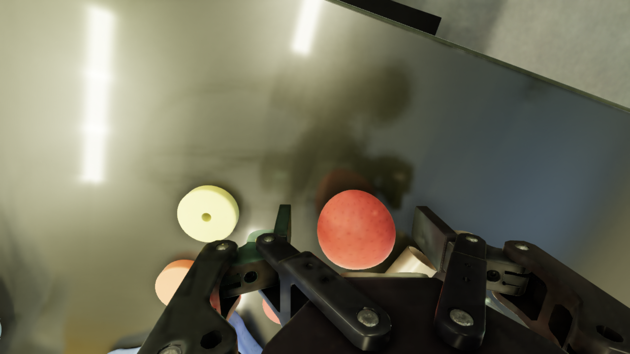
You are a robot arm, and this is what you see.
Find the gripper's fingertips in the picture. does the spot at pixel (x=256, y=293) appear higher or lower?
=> lower
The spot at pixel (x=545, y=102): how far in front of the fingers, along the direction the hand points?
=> 1.0 cm
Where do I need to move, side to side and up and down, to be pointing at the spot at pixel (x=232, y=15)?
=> 6.8 cm to the left, 11.5 cm up
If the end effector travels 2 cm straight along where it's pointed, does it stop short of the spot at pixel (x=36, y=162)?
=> no
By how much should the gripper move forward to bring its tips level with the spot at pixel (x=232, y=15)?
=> 1.0 cm
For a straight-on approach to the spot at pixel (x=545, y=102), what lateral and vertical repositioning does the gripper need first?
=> 12.1 cm to the right, 7.0 cm up
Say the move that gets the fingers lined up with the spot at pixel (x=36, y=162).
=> 19.6 cm to the left, 3.4 cm up
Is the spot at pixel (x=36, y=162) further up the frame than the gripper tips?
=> yes
